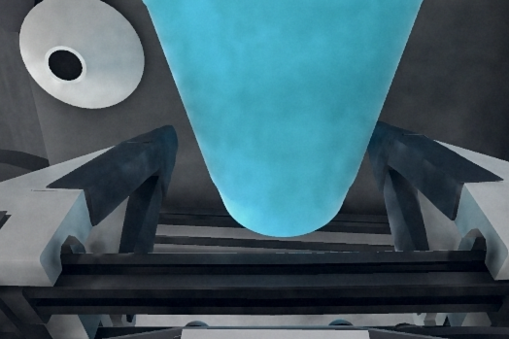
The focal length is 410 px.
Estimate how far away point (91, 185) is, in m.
0.10
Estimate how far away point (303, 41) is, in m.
0.10
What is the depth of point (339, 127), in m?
0.12
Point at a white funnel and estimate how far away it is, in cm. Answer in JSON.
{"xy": [93, 23], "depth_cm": 17.7}
